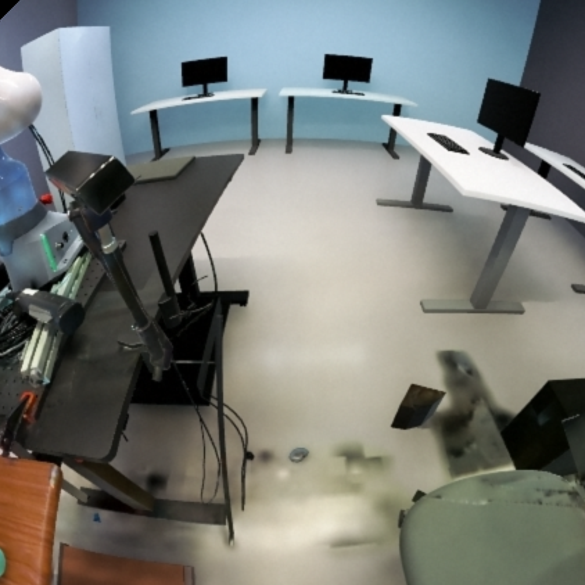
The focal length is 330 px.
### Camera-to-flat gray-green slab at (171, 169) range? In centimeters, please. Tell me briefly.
Somewhere near 110.1 cm.

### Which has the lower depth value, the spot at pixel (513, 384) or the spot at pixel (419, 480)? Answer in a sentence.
The spot at pixel (419, 480) is closest.

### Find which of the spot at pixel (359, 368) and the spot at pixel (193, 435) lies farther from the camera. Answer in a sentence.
The spot at pixel (359, 368) is more distant.

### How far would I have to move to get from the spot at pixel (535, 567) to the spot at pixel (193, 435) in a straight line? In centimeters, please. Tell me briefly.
approx 114.9 cm

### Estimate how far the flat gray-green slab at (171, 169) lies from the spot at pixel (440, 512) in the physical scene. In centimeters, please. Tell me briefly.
Looks like 126.7 cm.

